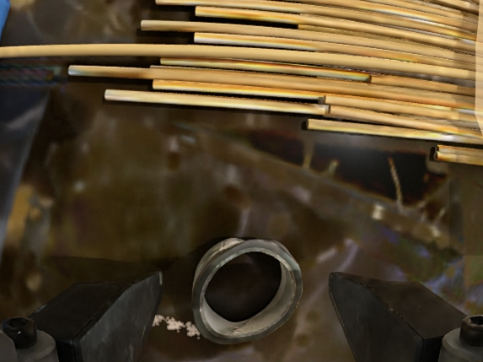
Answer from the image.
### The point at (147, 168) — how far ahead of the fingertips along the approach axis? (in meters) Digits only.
0.010

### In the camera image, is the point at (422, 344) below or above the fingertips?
below

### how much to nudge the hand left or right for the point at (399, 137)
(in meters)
right: 0.056

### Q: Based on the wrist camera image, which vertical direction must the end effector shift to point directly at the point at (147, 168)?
up

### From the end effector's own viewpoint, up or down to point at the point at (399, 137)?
up

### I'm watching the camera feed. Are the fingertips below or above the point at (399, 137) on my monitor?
below

